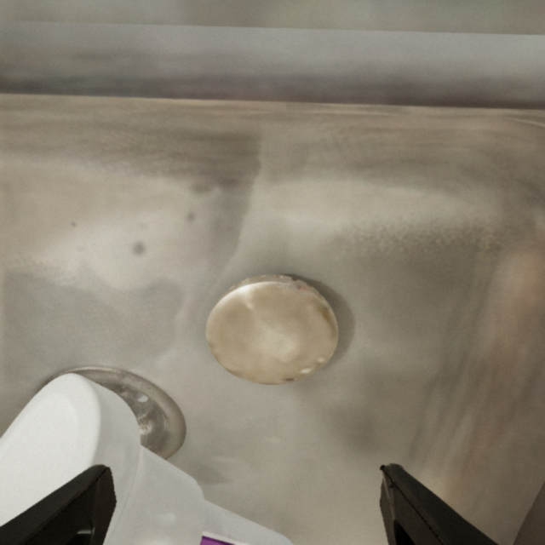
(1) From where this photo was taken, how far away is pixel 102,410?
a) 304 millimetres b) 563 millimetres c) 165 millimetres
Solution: c)
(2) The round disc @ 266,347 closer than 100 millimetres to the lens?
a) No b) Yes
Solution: a)
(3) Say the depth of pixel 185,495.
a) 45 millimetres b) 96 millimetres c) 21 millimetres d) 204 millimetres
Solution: d)
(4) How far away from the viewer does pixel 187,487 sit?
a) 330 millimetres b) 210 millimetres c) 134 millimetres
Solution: b)
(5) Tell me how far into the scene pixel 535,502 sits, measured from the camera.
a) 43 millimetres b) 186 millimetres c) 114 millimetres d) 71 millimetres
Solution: b)
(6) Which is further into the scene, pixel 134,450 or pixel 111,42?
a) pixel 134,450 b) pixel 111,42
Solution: a)
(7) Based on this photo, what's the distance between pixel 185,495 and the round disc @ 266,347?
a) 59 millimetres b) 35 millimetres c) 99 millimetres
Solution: c)
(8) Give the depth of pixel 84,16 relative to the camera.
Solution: 19 millimetres
